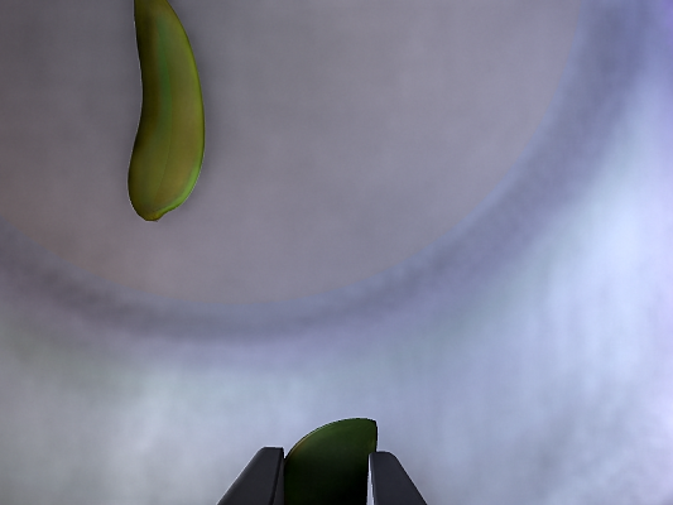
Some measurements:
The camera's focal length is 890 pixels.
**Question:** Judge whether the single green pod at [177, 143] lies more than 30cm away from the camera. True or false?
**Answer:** False

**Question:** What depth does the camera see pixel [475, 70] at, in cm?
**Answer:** About 16.7cm

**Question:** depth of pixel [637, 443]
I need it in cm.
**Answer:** About 16.8cm

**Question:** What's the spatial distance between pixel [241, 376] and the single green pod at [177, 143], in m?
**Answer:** About 0.052m

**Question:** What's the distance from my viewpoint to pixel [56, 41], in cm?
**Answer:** About 15.4cm

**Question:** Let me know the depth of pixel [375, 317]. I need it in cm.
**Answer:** About 18.8cm

